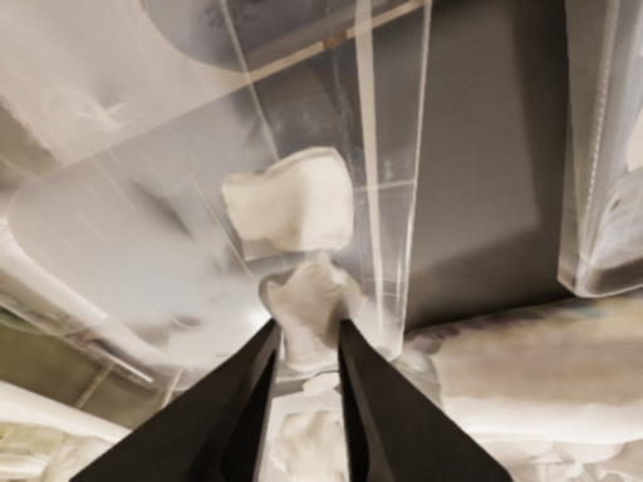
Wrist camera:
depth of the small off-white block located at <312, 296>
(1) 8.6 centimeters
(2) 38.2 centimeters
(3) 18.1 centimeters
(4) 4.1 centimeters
1
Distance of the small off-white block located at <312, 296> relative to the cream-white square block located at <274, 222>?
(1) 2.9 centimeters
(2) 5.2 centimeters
2
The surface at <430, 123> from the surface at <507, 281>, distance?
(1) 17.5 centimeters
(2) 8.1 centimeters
1
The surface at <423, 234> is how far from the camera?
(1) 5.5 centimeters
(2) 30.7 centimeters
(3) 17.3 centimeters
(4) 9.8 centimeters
3
